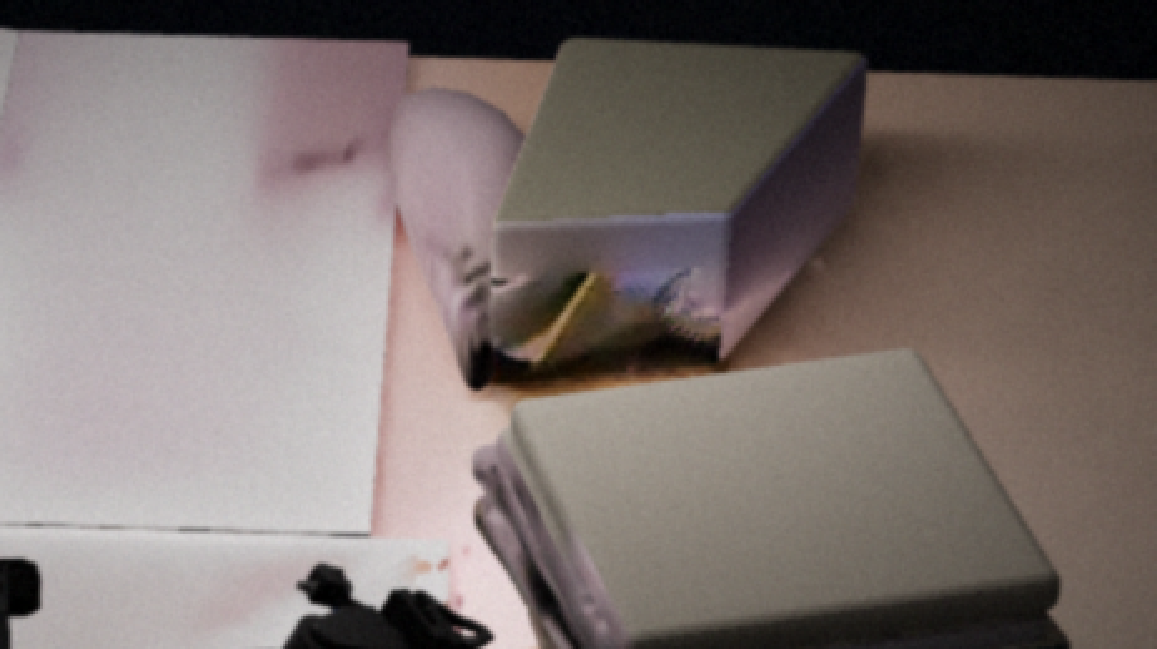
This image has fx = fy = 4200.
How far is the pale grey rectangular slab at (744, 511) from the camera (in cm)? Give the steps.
Physical size ≈ 37.0 cm
Opposite edges: (563, 538), (996, 475)
Apparent size = sqrt((996 - 563)^2 + (538 - 475)^2) = 438 px
Distance = focal length * physical size / apparent size = 4200 * 37.0 / 438 = 354.8 cm
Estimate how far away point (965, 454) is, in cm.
351.8
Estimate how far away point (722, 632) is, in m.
3.342
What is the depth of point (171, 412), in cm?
408.9
